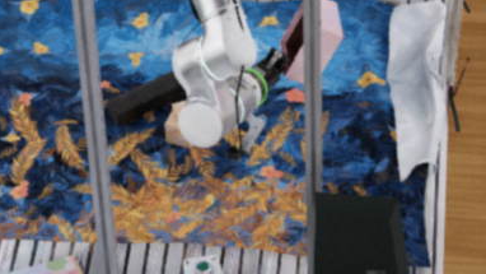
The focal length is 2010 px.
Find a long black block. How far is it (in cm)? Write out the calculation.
Position in the image: (134, 107)
Endpoints: (139, 86), (150, 110)
Apparent size = sqrt((150 - 139)**2 + (110 - 86)**2) = 26 px
True size ~ 6.0 cm
Depth = focal length * true size / apparent size = 2010 * 6.0 / 26 = 463.8 cm
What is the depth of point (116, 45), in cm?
472.2
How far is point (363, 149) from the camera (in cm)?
443.5
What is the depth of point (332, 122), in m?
4.499
